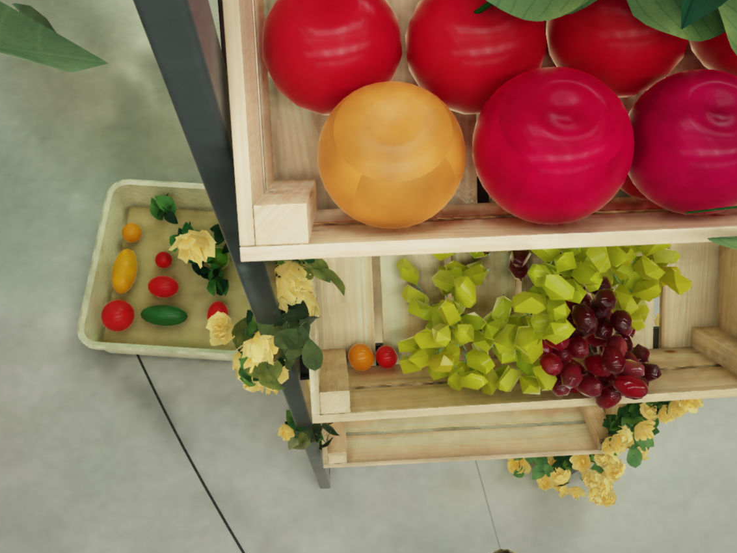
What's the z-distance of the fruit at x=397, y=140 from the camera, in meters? approx. 0.41 meters
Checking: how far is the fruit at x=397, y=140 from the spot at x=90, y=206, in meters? approx. 1.53 meters
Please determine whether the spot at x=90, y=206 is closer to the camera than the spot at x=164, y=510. no
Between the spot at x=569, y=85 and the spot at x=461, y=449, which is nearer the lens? the spot at x=569, y=85
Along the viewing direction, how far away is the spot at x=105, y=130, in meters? approx. 1.87 meters
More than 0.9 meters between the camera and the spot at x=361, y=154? no
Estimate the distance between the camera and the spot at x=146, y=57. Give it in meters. approx. 1.95 meters
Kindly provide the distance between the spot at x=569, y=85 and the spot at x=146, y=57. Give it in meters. approx. 1.72 meters
